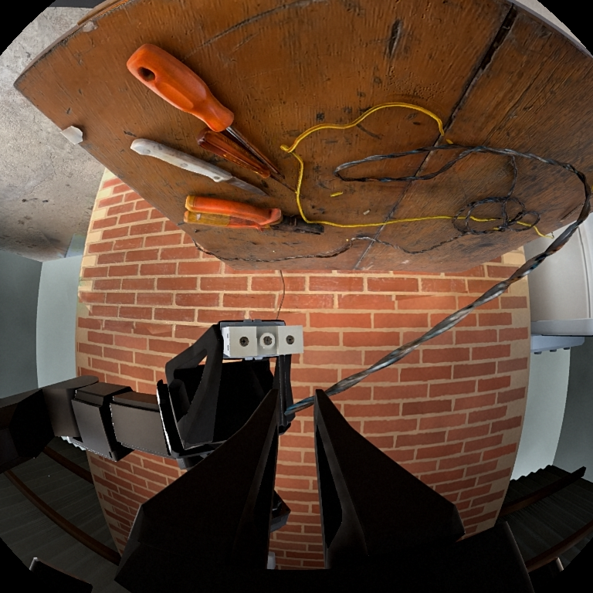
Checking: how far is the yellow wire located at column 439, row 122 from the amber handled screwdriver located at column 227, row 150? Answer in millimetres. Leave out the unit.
182
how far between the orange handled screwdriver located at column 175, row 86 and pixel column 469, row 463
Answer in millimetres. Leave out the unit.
1267
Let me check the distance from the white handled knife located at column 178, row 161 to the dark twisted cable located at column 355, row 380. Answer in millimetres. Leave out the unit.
245
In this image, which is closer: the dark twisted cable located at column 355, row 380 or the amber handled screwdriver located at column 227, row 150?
dark twisted cable
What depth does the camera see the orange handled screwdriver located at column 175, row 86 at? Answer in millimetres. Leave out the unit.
115
